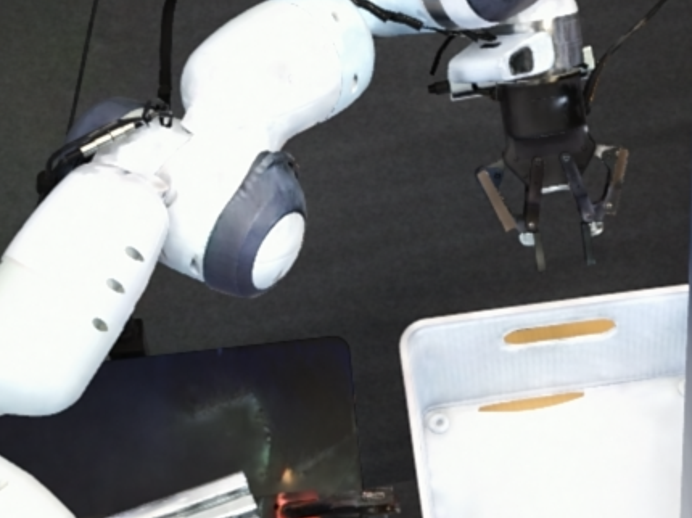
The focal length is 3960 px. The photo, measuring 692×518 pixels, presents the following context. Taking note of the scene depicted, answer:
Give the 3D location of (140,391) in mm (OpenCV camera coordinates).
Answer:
(-187, 121, 3607)

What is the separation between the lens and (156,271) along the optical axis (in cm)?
461.1

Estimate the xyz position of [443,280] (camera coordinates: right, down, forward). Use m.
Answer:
(0.113, 0.025, 4.584)

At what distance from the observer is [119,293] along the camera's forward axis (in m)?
3.109

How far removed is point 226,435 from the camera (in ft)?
11.749

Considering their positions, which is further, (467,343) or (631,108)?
(631,108)

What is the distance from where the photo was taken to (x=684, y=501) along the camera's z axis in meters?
1.786

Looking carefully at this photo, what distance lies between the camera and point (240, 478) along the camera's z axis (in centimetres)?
350.3

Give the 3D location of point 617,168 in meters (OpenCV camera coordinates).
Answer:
(0.243, -0.082, 3.555)

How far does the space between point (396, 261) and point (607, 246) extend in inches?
9.63

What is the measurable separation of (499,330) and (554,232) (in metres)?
1.034

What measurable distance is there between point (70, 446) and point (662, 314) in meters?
0.549

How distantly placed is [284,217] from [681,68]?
5.263ft

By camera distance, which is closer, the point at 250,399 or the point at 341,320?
the point at 250,399

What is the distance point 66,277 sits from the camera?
3089mm

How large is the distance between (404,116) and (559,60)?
118.1 cm

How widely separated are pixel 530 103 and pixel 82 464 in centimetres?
51.9

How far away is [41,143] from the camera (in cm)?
470.0

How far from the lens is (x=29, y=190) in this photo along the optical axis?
15.324 ft

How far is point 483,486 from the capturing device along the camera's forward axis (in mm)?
3645
